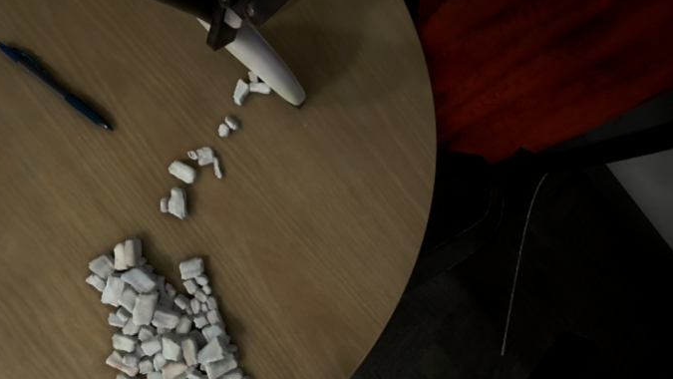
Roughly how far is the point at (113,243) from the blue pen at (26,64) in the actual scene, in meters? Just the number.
0.21
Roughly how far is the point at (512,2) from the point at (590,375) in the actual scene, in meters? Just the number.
0.44
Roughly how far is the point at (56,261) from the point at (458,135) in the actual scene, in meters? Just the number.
0.56
